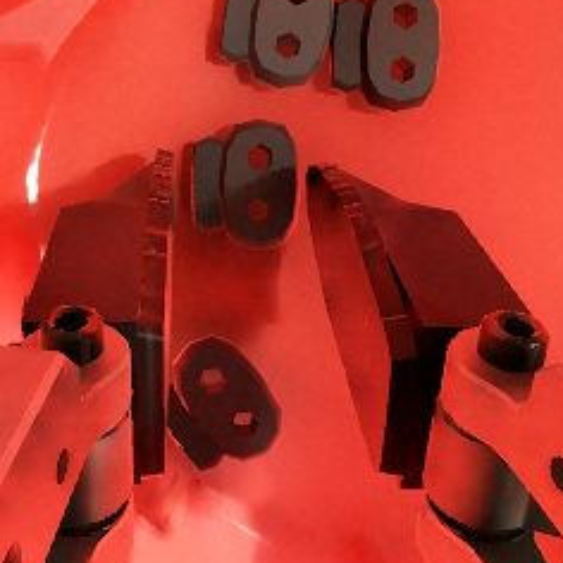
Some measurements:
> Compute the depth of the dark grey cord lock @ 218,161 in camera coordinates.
The camera is 13.3 centimeters from the dark grey cord lock @ 218,161.
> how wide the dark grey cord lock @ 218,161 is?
Approximately 1.8 centimeters.
